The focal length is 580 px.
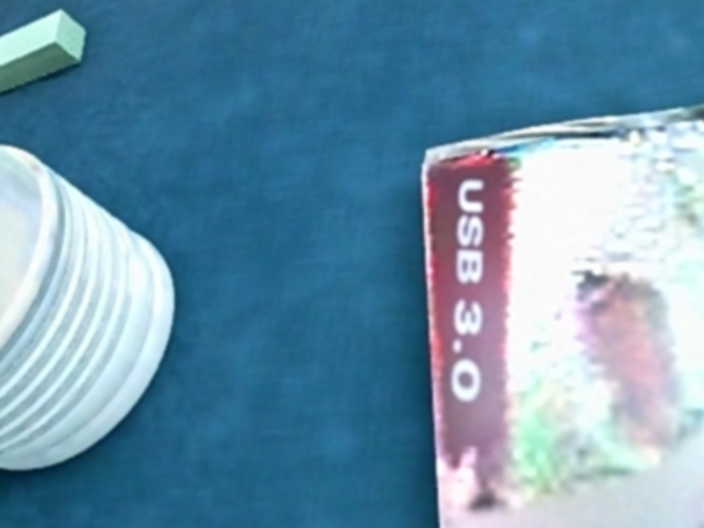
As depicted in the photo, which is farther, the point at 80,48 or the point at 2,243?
the point at 80,48

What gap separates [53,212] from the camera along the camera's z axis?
15.3 centimetres

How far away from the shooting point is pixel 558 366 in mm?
110

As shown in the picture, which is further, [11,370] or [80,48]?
[80,48]

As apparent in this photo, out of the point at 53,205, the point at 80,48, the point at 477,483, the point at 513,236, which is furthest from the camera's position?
the point at 80,48

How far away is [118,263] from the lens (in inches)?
6.66

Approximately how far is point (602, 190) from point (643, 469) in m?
0.06

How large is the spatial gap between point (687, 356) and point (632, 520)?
32 mm

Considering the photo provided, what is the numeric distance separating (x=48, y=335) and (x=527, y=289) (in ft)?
0.36

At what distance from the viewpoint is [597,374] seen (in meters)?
0.11

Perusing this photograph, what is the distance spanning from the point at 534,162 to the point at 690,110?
0.04 m

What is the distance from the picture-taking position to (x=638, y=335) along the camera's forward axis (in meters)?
0.11

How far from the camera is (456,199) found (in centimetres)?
13.9

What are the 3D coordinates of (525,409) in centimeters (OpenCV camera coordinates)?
(3.5, 2.9, 11.0)

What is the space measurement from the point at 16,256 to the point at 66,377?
3.1 cm

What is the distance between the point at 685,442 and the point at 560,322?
0.107ft

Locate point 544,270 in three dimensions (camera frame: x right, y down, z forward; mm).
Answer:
(43, 1, 121)

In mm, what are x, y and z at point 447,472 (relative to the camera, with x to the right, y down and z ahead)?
(19, 41, 111)

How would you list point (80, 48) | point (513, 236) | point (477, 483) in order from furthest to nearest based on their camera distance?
point (80, 48), point (513, 236), point (477, 483)

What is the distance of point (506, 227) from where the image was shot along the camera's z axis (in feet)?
0.42

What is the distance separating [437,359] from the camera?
123 millimetres

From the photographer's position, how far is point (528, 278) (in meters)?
0.12

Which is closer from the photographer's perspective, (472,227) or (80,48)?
(472,227)
